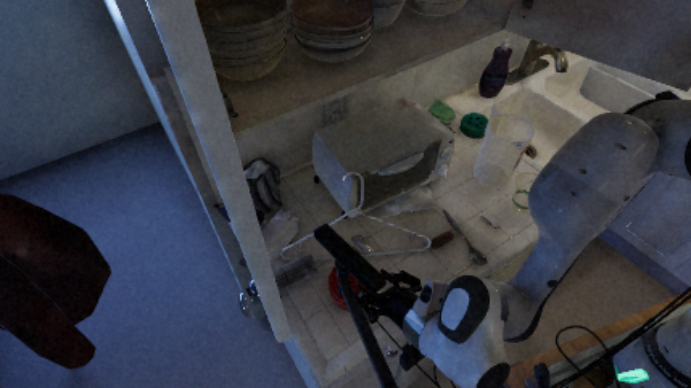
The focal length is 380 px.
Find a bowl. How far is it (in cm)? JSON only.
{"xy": [247, 73], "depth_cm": 73.9}
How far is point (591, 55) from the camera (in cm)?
83.4
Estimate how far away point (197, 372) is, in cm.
173.4
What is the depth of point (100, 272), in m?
1.680
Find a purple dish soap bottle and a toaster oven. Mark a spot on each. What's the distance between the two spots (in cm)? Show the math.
Purple dish soap bottle: at (488, 82), depth ≈ 147.0 cm
Toaster oven: at (374, 140), depth ≈ 109.5 cm
Offset across the image ≈ 54.7 cm
Depth offset = 147.0 - 109.5 = 37.5 cm
Total distance = √(offset across the image² + depth offset²) = √(54.7² + 37.5²) = 66.3 cm
